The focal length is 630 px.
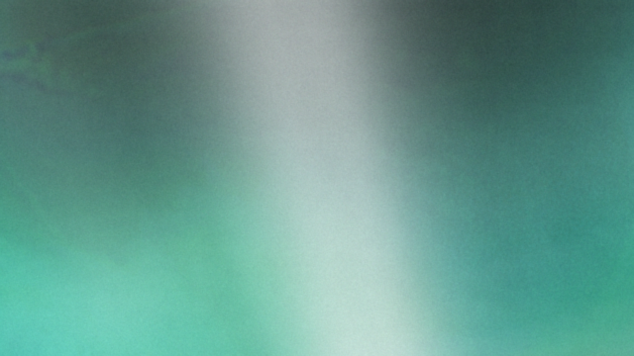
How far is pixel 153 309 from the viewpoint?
0.188m

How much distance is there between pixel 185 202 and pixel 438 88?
0.074m

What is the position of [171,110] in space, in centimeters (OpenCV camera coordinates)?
(-3.7, -1.8, 16.3)

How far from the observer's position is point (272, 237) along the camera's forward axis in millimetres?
178

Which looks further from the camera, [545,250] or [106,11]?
[545,250]

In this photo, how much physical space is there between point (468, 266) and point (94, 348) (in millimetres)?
116

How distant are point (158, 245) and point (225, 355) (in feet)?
0.141

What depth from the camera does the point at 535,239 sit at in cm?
17.8

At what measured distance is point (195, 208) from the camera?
0.174m

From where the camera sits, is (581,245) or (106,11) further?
(581,245)

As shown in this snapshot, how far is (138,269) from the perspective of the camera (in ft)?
0.599

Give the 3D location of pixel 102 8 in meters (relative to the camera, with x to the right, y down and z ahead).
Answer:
(-0.052, -0.041, 0.152)

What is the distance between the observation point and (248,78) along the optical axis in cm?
15.9

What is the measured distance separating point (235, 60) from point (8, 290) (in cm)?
9.8

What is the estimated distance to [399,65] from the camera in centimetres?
15.8

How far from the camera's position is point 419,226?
177 millimetres

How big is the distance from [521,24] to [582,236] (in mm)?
65

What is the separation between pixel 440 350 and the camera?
0.195 metres

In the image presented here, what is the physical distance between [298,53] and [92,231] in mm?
78

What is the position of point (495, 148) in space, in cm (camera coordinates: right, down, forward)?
(4.7, -0.8, 16.7)

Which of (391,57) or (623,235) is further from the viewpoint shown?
(623,235)
